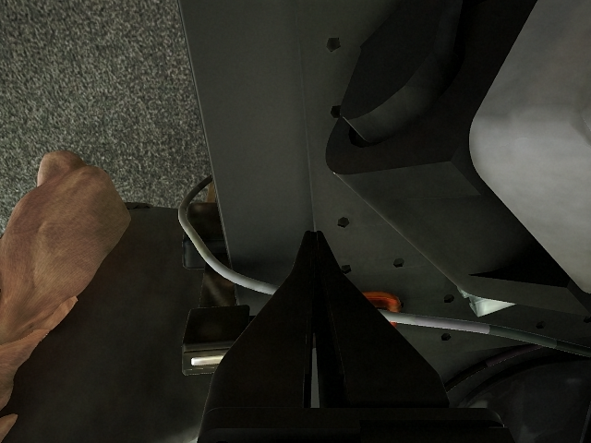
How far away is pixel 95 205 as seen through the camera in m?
0.429

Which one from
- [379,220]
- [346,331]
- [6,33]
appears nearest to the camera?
[346,331]

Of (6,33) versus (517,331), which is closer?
(517,331)

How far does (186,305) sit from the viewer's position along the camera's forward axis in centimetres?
43.1

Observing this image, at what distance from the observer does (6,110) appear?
95.9 centimetres

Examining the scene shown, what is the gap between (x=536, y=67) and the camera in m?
0.100

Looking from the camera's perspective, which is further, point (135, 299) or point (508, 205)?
point (135, 299)

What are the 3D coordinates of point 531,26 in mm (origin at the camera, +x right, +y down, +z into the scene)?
(54, -45, 112)

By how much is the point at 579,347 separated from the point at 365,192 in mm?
165

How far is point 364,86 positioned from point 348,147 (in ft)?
0.061

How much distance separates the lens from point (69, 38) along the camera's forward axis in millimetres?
904

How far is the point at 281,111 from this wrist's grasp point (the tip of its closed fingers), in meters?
0.065

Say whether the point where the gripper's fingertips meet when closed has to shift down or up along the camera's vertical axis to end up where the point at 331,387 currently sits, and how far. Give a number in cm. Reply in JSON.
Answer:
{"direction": "down", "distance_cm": 3.3}

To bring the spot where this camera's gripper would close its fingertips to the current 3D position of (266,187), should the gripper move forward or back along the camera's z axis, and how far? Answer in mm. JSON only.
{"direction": "forward", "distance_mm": 48}

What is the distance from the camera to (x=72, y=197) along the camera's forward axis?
0.418 meters

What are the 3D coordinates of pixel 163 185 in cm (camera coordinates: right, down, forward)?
(-29.0, -7.8, 106.6)

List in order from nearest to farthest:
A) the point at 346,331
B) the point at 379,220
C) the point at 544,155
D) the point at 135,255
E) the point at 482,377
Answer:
1. the point at 544,155
2. the point at 346,331
3. the point at 379,220
4. the point at 482,377
5. the point at 135,255

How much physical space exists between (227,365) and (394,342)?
39mm

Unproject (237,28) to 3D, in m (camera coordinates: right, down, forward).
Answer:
(-0.022, -0.074, 0.186)

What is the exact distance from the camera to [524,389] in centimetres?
28.6

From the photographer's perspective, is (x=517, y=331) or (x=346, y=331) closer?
(x=346, y=331)

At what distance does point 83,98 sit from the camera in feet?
3.148

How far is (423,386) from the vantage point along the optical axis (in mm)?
102

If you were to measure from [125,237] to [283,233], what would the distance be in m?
0.342

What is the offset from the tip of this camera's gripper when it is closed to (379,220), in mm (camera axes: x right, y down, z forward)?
(31, -9, 46)

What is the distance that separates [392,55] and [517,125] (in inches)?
2.28

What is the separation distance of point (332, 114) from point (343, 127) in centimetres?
3.7
